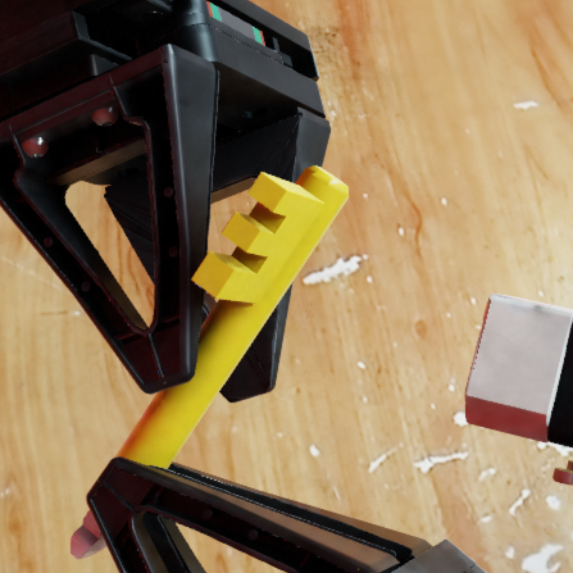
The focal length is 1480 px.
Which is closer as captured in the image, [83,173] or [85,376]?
[83,173]

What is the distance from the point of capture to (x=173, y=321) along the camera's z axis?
14.24 inches

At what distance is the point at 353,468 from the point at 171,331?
0.259m

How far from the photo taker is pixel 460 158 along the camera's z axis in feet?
2.293

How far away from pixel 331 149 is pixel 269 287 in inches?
13.44

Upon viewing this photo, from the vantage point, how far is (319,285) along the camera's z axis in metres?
0.654

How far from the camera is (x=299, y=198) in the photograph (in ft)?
1.125

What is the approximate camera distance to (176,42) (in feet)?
1.197

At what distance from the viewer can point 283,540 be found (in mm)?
356

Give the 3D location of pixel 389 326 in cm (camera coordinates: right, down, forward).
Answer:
(4.5, 1.7, 64.4)

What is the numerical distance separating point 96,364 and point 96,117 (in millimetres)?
280

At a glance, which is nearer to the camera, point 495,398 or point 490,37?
point 495,398

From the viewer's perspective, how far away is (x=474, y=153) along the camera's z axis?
2.301 feet

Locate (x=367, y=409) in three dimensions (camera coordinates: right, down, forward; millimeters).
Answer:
(34, 52, 620)

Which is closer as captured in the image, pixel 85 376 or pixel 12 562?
pixel 12 562

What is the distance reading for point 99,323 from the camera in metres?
0.365

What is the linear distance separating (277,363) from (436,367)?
0.243 m

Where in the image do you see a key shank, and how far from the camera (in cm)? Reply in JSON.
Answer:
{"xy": [295, 218], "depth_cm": 34.9}
